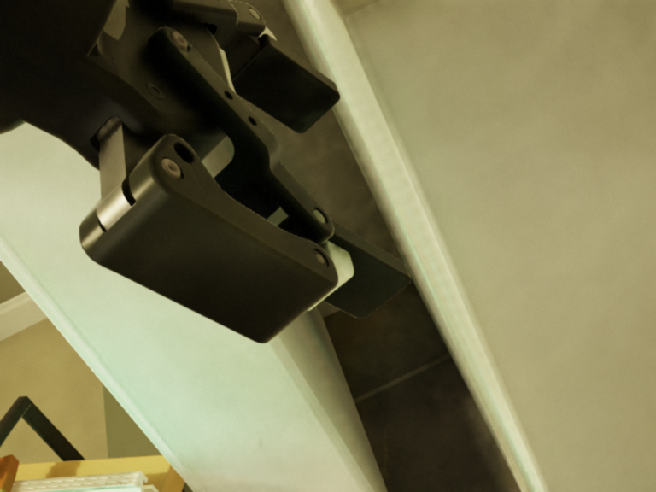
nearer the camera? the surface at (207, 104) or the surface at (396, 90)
the surface at (207, 104)
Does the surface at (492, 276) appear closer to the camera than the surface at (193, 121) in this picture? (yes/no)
no
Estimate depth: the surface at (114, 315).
roughly 74.5 cm
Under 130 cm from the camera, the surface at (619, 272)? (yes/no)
yes
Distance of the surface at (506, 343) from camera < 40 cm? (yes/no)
no
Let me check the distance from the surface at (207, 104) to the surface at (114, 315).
roughly 52.8 cm
